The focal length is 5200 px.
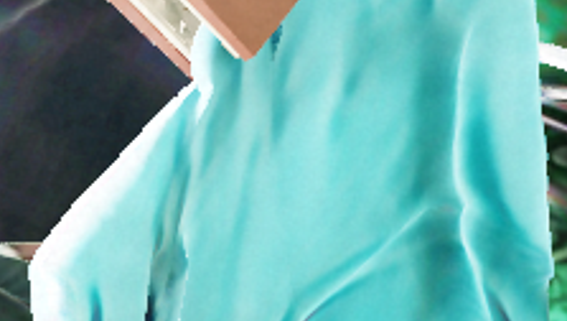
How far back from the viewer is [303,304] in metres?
1.209

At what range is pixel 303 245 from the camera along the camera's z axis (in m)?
1.206

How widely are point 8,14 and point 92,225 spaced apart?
554 mm

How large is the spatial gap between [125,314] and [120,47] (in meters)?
0.529

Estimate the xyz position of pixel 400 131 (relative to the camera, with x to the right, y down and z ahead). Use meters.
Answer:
(0.028, -0.007, 1.226)

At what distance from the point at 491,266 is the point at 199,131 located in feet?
0.477

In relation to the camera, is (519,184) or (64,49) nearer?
(519,184)

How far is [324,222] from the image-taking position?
1.209 m

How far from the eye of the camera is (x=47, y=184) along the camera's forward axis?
1.618 meters

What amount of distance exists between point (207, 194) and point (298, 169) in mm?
39

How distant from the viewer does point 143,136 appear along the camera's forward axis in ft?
3.741

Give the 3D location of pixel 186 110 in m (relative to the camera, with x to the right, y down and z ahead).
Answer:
(-0.021, -0.011, 1.149)

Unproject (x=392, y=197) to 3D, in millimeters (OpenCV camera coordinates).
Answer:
(26, 9, 1229)

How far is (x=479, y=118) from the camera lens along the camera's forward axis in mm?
1249

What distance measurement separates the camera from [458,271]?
4.125 feet

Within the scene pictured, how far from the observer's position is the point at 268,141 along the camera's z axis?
118.3 cm

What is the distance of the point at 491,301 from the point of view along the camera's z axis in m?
1.277

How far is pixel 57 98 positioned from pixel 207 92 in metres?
0.494
